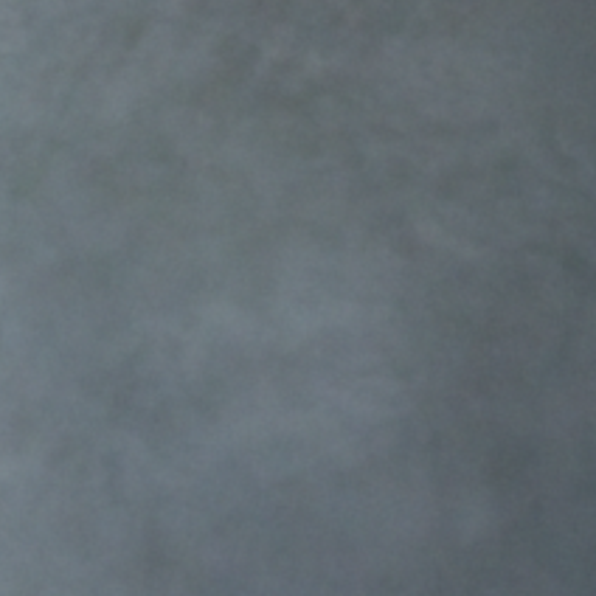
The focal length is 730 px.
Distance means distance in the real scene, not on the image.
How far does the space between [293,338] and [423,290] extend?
0.102ft

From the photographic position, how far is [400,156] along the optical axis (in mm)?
170

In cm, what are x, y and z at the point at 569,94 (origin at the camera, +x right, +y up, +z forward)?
(7.2, 5.4, 17.9)

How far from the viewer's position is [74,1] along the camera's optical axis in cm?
17.4

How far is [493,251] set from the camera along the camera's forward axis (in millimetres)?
166

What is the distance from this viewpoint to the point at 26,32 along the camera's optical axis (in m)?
0.170

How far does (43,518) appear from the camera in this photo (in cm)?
14.3

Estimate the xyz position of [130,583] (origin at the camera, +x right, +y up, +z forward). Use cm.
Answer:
(-3.4, -5.9, 14.1)

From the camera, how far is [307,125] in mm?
170

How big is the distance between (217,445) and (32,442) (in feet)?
0.131

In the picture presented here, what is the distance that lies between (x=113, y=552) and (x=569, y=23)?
0.583 feet

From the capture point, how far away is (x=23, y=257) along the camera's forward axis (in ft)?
0.512

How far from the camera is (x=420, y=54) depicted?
0.177m

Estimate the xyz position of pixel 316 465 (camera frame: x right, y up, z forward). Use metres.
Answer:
(0.004, -0.035, 0.151)

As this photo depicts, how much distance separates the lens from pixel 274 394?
15.3cm
